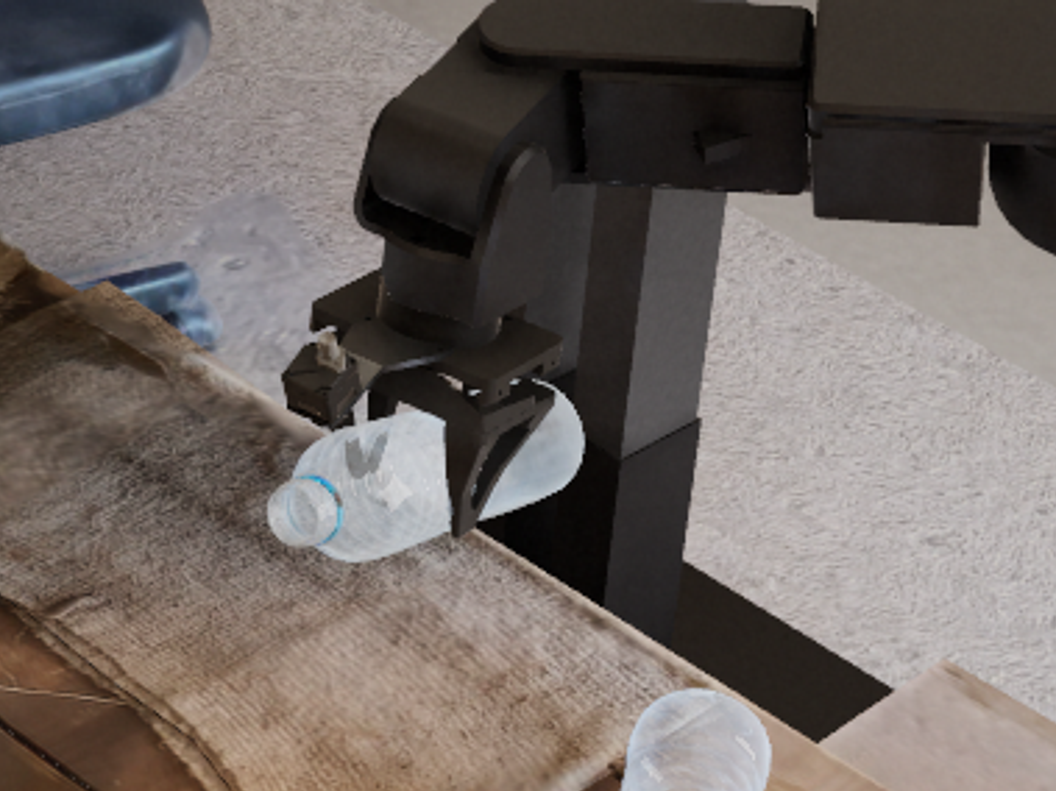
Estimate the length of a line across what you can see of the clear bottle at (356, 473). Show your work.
True span ≈ 6.2 cm
Edges: (345, 427), (378, 559)
Apparent span = √((378 − 345)² + (559 − 427)²) = 136 px
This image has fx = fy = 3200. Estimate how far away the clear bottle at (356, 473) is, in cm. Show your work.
Depth = focal length × true span ÷ apparent span = 3200 × 6.2 ÷ 136 = 145.9 cm
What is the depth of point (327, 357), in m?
1.392
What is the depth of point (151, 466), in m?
1.676
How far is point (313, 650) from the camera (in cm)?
156.6
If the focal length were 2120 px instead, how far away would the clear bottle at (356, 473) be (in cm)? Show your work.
Depth = focal length × true span ÷ apparent span = 2120 × 6.2 ÷ 136 = 96.6 cm
